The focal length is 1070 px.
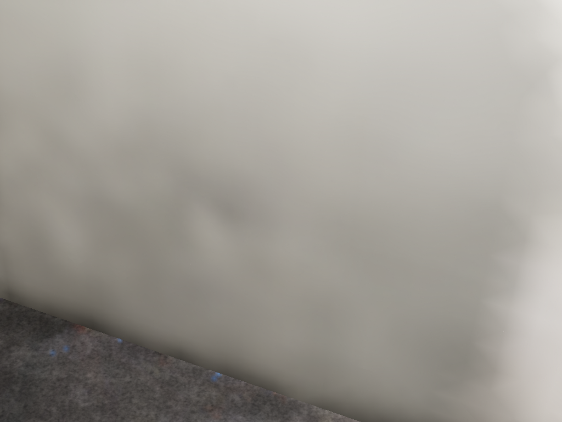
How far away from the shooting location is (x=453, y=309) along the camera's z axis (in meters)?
3.611

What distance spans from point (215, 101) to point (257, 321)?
0.938 meters

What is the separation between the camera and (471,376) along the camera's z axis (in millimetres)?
3752

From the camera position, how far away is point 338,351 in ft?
12.949

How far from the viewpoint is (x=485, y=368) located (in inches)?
145.81

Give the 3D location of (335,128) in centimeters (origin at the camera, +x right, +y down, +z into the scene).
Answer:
(17.0, -26.0, 337.8)

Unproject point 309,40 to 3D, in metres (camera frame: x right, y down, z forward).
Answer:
(0.087, -0.513, 3.230)

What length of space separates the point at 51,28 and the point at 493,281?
168.8cm

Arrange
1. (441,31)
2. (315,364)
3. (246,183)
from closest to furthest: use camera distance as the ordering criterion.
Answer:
(441,31), (246,183), (315,364)

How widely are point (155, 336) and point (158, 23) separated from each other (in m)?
1.427

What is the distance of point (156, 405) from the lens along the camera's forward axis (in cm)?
413.9

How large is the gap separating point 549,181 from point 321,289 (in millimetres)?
971

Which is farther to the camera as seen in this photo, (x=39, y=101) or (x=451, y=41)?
(x=39, y=101)

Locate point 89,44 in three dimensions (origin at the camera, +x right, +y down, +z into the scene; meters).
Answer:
(-0.639, -0.556, 3.583)

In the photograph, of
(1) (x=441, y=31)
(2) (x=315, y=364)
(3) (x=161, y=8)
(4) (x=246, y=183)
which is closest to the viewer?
(1) (x=441, y=31)

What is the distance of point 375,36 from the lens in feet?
10.278

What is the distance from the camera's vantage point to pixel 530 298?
11.325 ft

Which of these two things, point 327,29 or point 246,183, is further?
point 246,183

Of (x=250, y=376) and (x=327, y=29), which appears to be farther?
(x=250, y=376)

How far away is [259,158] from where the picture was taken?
11.720 ft

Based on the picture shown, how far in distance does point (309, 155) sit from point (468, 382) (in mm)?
1007

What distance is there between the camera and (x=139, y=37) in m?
3.483

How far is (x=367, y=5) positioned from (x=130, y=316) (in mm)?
1800
